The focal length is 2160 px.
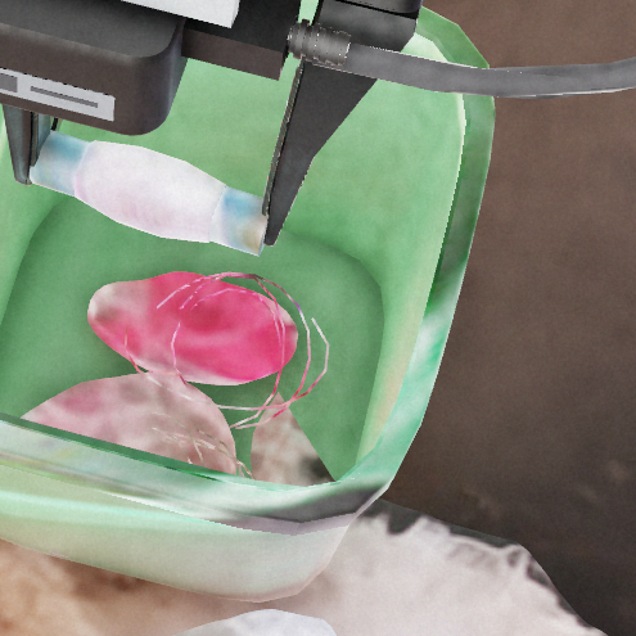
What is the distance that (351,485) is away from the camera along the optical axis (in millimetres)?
574

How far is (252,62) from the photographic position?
1.317 ft

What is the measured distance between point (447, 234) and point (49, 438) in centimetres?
12.5

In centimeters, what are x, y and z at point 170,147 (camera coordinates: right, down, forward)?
(-4.9, -5.7, 72.4)

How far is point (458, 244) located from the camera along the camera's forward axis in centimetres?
60.1

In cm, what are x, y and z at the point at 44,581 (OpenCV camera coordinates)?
(-8.9, 8.6, 70.3)

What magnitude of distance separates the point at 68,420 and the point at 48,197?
0.274ft

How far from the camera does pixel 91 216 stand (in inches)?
29.69

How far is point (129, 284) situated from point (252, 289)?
0.141 ft

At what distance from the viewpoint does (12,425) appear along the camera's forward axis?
0.568 m

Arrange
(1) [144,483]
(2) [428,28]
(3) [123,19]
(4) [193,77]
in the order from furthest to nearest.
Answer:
(4) [193,77] > (2) [428,28] > (1) [144,483] > (3) [123,19]

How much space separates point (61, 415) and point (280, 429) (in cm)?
7.5

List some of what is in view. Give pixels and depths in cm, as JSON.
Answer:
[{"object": "small cylinder", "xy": [90, 171], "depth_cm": 50.3}]

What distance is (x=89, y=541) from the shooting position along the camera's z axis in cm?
67.1

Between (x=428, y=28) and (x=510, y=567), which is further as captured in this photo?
(x=510, y=567)

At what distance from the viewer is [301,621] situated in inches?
24.66

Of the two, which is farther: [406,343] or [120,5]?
[406,343]

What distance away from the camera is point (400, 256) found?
71.9 centimetres
